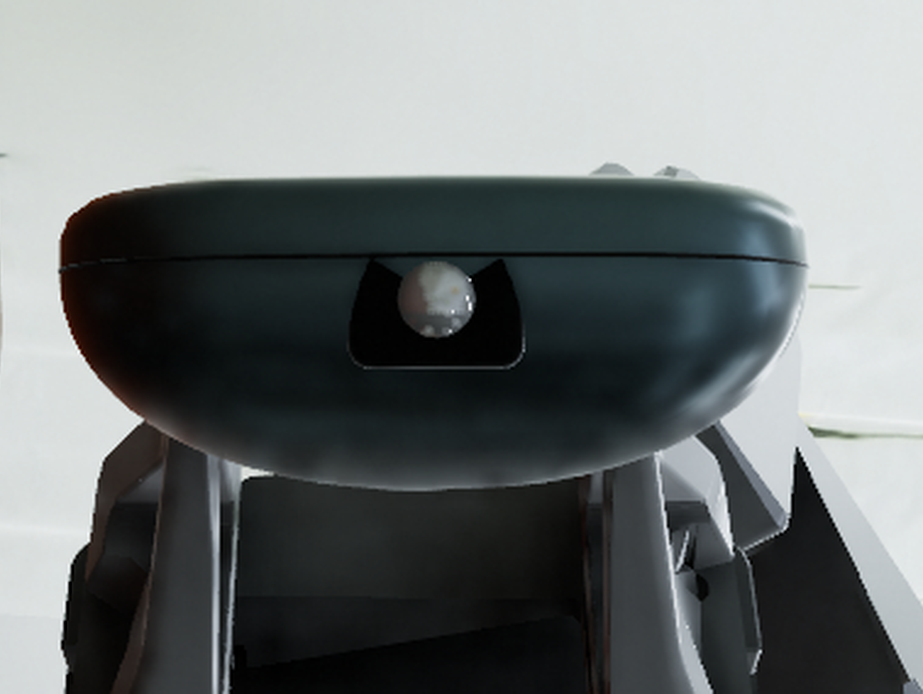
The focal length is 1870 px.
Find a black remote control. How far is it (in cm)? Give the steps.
Pixel: (550, 382)
Opposite edges: (70, 332), (796, 332)
Span in the image = 796 - 70 = 726 px
Actual span ≈ 3.9 cm
Distance from the camera = focal length × actual span / span in the image = 1870 × 3.9 / 726 = 10.0 cm
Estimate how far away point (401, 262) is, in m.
0.096
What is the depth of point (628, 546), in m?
0.198
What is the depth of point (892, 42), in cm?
71.9
